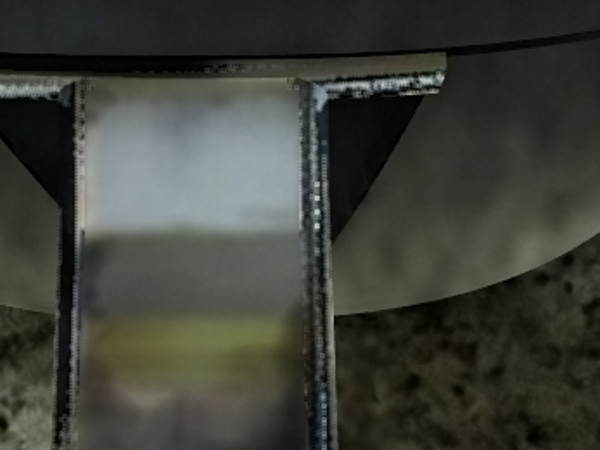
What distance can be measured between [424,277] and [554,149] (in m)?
0.077

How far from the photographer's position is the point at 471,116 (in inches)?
4.57

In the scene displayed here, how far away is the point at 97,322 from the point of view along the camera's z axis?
95mm

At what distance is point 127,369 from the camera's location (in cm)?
9.4

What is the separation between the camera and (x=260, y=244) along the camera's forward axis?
0.322 feet

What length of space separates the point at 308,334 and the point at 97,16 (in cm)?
3.6

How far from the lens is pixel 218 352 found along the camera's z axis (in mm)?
95

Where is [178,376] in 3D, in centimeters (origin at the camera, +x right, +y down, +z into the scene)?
(-1.2, 1.4, 9.4)

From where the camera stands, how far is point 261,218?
0.099m

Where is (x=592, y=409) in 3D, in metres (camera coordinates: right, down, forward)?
(0.075, 0.047, 0.262)

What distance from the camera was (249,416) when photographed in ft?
0.308

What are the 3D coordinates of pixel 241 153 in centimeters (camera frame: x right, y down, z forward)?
(-0.6, -0.7, 9.9)

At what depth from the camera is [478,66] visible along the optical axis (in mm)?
104

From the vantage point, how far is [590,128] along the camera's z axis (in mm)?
128
